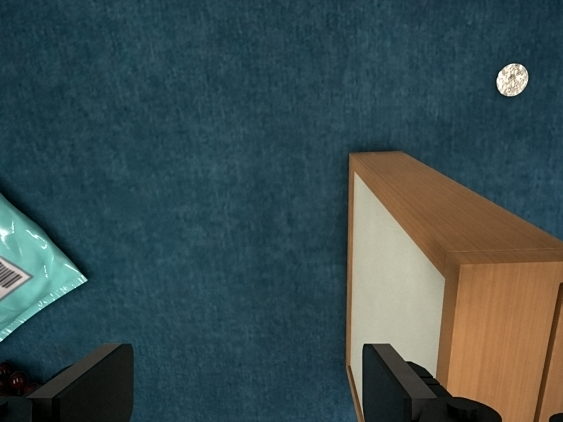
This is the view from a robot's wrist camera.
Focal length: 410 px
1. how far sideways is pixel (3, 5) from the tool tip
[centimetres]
Left 21.3 cm
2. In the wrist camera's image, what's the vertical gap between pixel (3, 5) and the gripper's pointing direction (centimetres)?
Up 21.4 cm
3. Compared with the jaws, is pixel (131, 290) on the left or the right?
Left
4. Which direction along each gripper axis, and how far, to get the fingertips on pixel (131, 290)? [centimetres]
Left 13.8 cm, down 2.7 cm and forward 28.8 cm
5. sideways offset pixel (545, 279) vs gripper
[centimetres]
Right 10.0 cm
